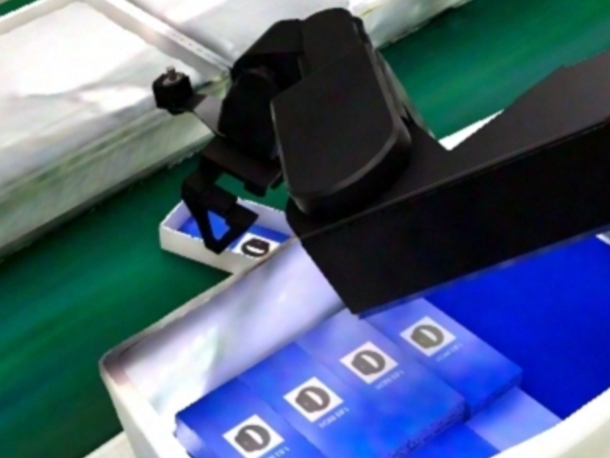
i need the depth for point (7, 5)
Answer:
In camera coordinates, point (7, 5) has a depth of 5.2 ft.
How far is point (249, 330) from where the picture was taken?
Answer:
Point (249, 330) appears at a camera distance of 3.5 ft.
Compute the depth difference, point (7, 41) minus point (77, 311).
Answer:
Along the optical axis, point (7, 41) is offset behind point (77, 311) by 0.7 ft.
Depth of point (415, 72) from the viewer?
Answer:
Relative to the camera, point (415, 72) sits at a depth of 4.8 ft.
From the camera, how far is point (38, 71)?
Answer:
From where the picture was taken, point (38, 71) is about 4.5 ft away.
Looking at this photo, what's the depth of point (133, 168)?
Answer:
In camera coordinates, point (133, 168) has a depth of 4.3 ft.
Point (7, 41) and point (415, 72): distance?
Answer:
Between point (7, 41) and point (415, 72), the distance is 1.4 ft.
